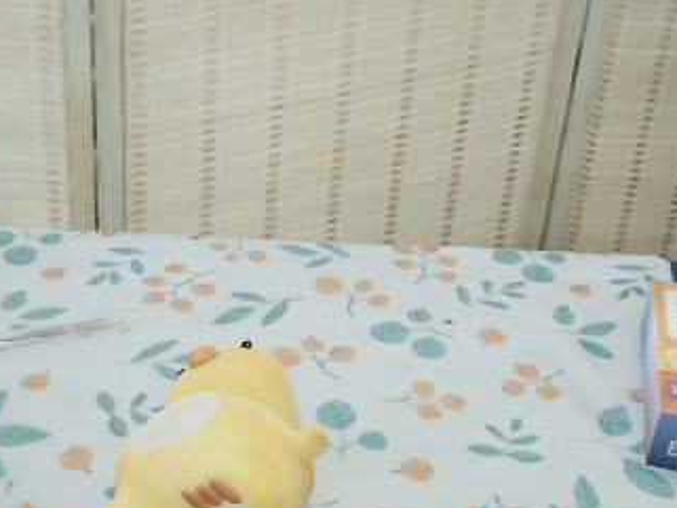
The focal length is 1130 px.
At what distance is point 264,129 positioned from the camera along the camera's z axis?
1.32m

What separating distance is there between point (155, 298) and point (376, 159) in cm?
40.0

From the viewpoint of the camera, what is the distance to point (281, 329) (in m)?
0.96

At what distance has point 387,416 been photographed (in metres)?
0.86

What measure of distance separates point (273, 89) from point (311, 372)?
0.48m

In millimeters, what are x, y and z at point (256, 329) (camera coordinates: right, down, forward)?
(-70, 64, 957)

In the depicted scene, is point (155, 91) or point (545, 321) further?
point (155, 91)

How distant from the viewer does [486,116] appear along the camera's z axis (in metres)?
1.24

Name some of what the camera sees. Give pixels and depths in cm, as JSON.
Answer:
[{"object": "yellow plush toy", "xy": [216, 462], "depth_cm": 63.9}]

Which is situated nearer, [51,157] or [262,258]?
[262,258]

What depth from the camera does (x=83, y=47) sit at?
1321mm

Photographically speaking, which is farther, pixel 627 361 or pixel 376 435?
pixel 627 361

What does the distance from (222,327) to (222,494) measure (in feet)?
1.14

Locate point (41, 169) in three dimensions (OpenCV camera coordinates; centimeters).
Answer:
(-36.1, -10.2, 136.9)

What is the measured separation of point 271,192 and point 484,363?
49.2 cm

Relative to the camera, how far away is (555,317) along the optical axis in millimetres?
1014

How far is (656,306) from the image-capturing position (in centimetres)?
94.1

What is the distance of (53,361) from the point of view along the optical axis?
0.89 metres
